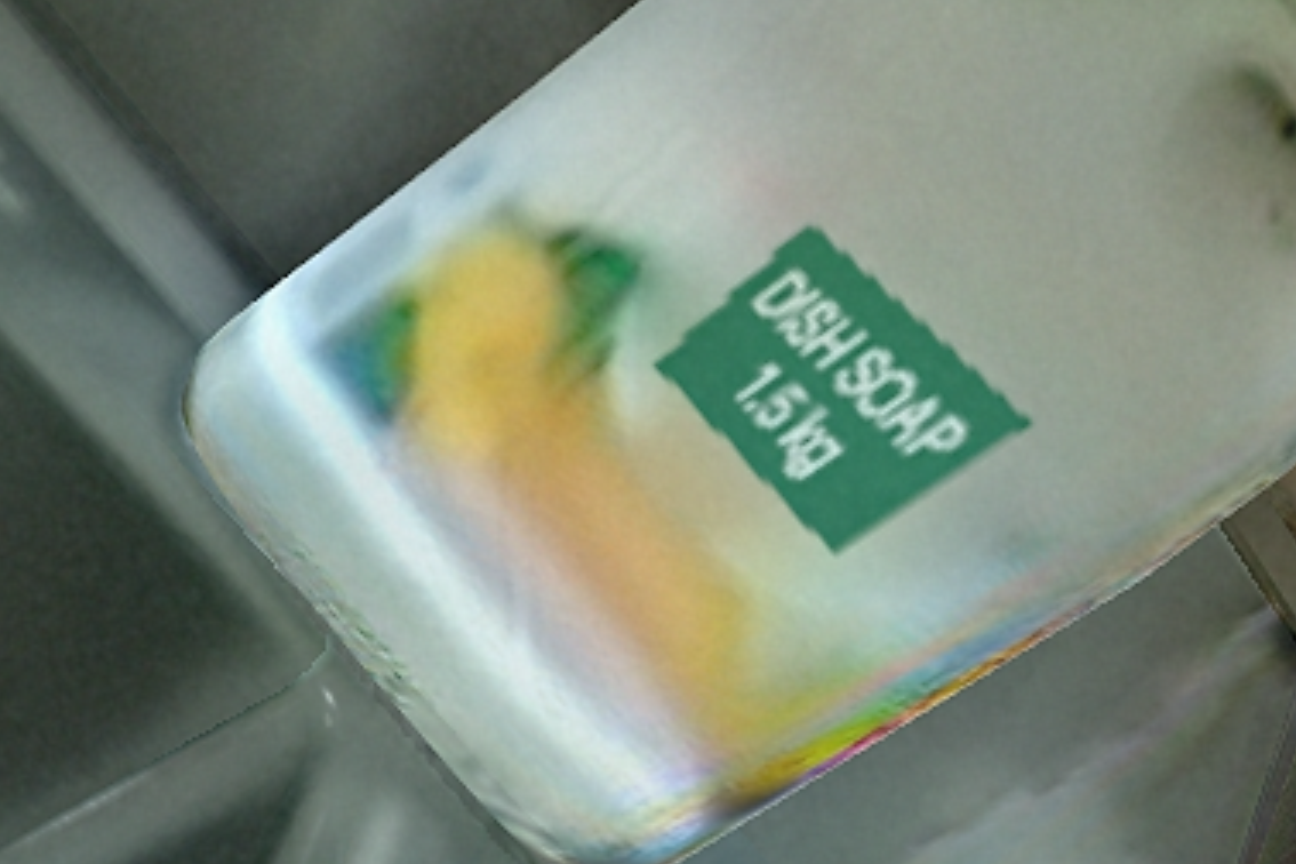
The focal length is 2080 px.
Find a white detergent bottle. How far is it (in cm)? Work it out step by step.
Position in the image: (989, 399)
Edge pixels: (607, 27), (1054, 634)
Span in the image = √((1054 - 607)² + (634 - 27)²) = 754 px
Real span ≈ 14.8 cm
Depth = focal length × real span / span in the image = 2080 × 14.8 / 754 = 40.8 cm
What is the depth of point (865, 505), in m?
0.41
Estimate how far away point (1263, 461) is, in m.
0.41
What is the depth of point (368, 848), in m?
0.41
